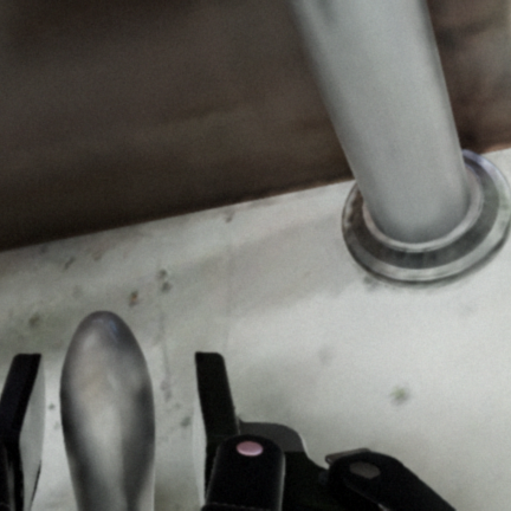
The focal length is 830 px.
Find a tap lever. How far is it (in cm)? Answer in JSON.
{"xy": [117, 438], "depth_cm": 17.2}
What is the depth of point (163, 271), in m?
0.265
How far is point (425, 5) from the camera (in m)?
0.167
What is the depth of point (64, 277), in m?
0.282
